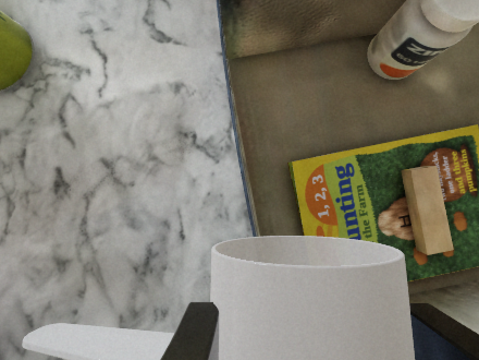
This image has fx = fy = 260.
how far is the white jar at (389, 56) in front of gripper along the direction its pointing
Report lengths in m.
0.165 meters forward.
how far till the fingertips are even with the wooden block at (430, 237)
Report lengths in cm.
About 17.4 centimeters.
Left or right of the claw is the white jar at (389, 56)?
Pretty sure it's right.
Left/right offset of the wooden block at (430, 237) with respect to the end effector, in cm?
14.8 centimeters right or so.
